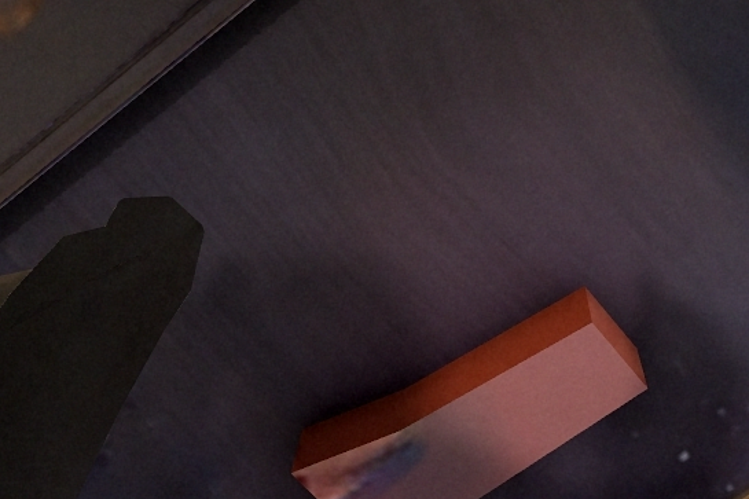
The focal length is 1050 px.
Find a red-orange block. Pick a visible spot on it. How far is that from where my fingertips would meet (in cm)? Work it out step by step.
Where the fingertips would meet: pixel (477, 225), depth ≈ 12.8 cm
Red-orange block: pixel (397, 448), depth ≈ 20.9 cm
Ahead = object depth - fingertip depth = 20.9 - 12.8 = 8.1 cm
Right of the fingertips ≈ -1.6 cm
Down from the fingertips ≈ 5.2 cm
Distance = √(ahead² + right² + down²) = √(8.1² + (-1.6)² + 5.2²) = 9.8 cm
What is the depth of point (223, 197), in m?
0.208
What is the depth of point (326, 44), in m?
0.198
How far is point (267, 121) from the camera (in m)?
0.203
